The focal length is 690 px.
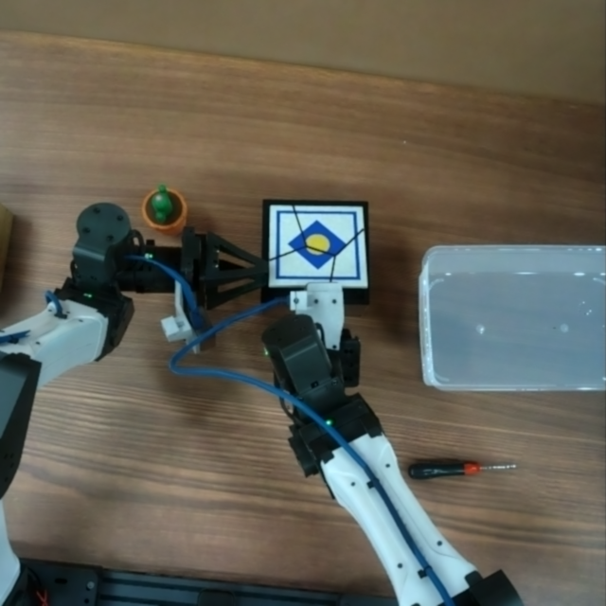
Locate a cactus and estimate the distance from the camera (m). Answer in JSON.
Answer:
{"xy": [172, 210], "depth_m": 0.921}

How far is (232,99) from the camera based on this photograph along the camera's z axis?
1.02 meters

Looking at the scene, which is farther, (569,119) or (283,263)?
(569,119)

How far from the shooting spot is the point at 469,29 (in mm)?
896

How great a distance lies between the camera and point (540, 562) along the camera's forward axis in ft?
2.97

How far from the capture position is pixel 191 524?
0.90 metres

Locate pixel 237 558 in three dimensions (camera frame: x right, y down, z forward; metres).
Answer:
(-0.085, 0.331, 0.893)

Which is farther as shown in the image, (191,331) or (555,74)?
(555,74)

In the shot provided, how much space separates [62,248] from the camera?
0.96 meters

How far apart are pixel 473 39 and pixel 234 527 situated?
28.28 inches

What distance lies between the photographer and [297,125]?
1.01 m

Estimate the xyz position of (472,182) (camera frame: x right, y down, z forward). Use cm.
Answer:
(24.7, -17.6, 100.5)

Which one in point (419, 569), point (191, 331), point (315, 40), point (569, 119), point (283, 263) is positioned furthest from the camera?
point (569, 119)

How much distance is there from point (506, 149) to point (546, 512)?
1.698ft

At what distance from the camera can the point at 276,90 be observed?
3.352 feet

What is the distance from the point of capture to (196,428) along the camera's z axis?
3.027 ft

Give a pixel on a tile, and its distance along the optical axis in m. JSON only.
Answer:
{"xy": [339, 250], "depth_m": 0.862}

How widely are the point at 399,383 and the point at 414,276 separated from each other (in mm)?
152

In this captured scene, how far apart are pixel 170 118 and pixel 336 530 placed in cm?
62.5
